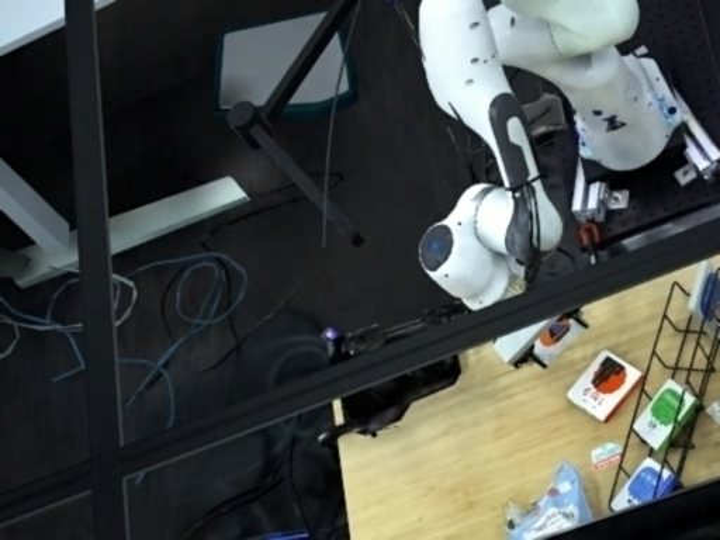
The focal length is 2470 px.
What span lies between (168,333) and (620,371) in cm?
176.3

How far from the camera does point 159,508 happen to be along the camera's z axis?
207.40 inches

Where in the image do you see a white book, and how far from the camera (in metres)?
(603, 378), 3.965 metres

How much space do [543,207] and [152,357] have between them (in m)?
2.019

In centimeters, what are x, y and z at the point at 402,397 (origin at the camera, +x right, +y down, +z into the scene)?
(7.2, 21.3, 414.0)

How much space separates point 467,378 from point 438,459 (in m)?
0.150

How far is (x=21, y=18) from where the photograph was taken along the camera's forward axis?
5.183m

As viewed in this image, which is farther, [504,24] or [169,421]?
[169,421]

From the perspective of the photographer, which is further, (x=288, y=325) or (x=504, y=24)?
(x=288, y=325)

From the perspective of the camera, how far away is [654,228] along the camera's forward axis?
415.3 cm

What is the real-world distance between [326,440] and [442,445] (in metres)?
0.215

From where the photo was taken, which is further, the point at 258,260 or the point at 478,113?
the point at 258,260

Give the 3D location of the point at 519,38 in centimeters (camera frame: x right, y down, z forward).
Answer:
(25.2, -36.5, 390.4)

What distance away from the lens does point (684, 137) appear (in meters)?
4.139

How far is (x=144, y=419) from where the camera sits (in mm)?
5417

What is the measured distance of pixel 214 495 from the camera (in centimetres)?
521.7

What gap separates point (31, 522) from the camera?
541.3cm

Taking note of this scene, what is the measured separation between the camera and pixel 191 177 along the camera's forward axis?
5.720 meters
